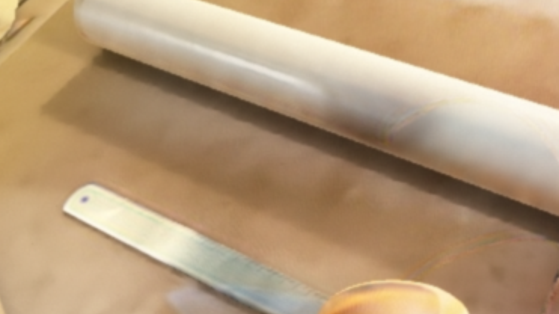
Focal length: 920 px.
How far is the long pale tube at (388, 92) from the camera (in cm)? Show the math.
True size ≈ 5.8 cm
Endpoints: (371, 146), (399, 62)
Size in pixels = √((399 − 371)² + (146 − 62)²) = 89 px
Distance from the camera = focal length × true size ÷ size in pixels = 920 × 5.8 ÷ 89 = 60.0 cm
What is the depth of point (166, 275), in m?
0.587
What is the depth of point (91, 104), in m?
0.727
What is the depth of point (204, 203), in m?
0.627
